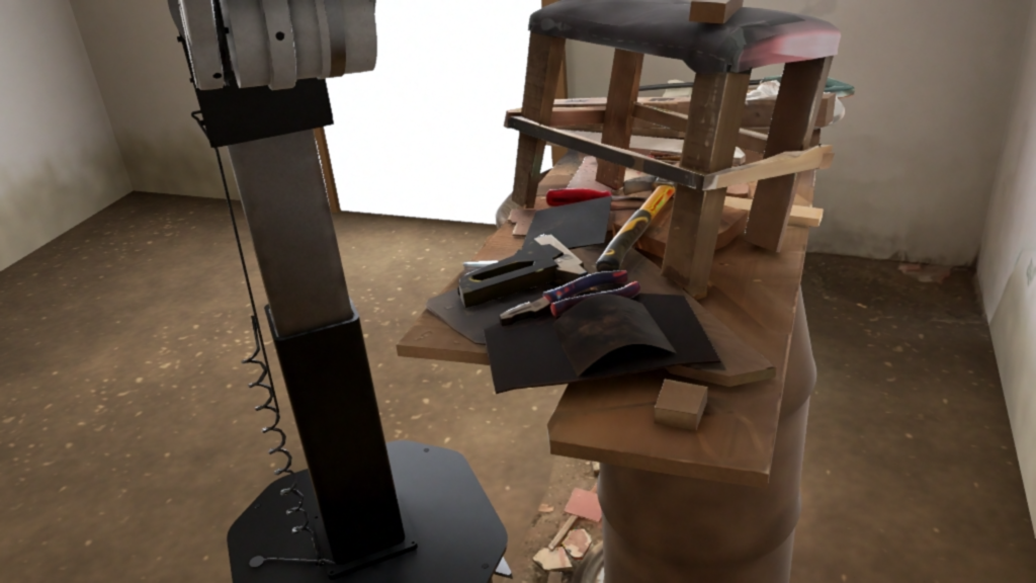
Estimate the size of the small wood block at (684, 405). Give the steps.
Actual size ≈ 4.7 cm
Edges: (657, 400), (703, 409)
Size in the image = sqrt((703 - 657)^2 + (409 - 400)^2) = 47 px
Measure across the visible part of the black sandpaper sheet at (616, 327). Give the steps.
Actual size ≈ 10.8 cm
Edges: (560, 342), (653, 319)
Size in the image = sqrt((653 - 560)^2 + (342 - 319)^2) = 96 px
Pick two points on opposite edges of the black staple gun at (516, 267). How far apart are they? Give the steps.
Actual size ≈ 15.2 cm
Edges: (459, 282), (573, 254)
Size in the image = sqrt((573 - 459)^2 + (282 - 254)^2) = 117 px
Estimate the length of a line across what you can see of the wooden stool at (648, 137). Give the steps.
Actual size ≈ 46.0 cm
Edges: (504, 122), (832, 158)
Size in the image = sqrt((832 - 504)^2 + (158 - 122)^2) = 330 px
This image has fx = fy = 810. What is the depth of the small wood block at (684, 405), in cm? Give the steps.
Distance from the camera = focal length * actual size / size in the image = 810 * 4.7 / 47 = 81.0 cm
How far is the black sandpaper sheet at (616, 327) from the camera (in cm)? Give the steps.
Distance from the camera = focal length * actual size / size in the image = 810 * 10.8 / 96 = 91.1 cm
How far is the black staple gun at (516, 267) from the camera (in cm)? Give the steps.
Distance from the camera = focal length * actual size / size in the image = 810 * 15.2 / 117 = 105.2 cm
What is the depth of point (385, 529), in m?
1.55
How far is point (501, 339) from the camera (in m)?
0.92
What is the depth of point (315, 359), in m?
1.33
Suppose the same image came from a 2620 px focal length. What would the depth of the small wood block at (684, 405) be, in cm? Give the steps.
Distance from the camera = focal length * actual size / size in the image = 2620 * 4.7 / 47 = 262.0 cm
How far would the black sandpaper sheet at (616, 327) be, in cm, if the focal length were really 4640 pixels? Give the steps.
Distance from the camera = focal length * actual size / size in the image = 4640 * 10.8 / 96 = 522.0 cm
